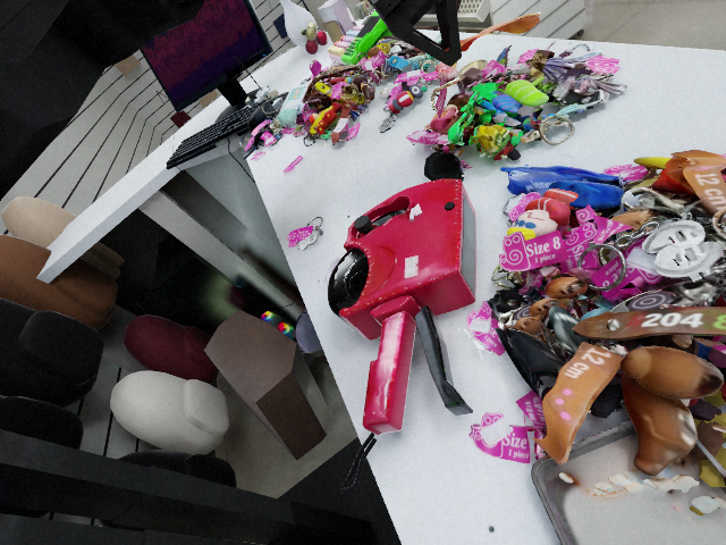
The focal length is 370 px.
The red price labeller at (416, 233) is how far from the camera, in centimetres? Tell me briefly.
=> That's 32.7cm.
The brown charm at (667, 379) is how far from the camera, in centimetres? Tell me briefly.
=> That's 17.7cm.
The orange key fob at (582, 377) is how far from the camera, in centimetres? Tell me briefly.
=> That's 20.4cm.
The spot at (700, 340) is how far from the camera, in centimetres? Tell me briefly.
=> That's 17.7cm.
